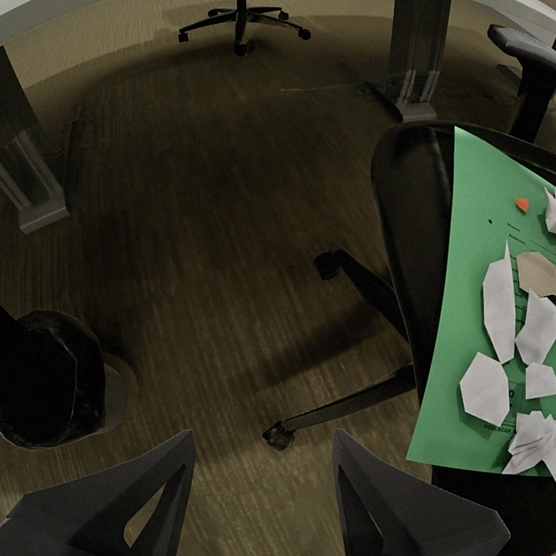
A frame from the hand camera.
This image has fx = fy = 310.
[INFO] closest to lens, the office chair @ (227,15) or the white pointed paper scrap @ (502,292): white pointed paper scrap
[INFO] the white crumpled paper @ (533,430) or pixel (474,304) farther away: pixel (474,304)
[INFO] pixel (472,462) camera depth (m): 0.171
[INFO] Distance (the white pointed paper scrap @ (502,292), pixel (527,99)) (m): 0.351
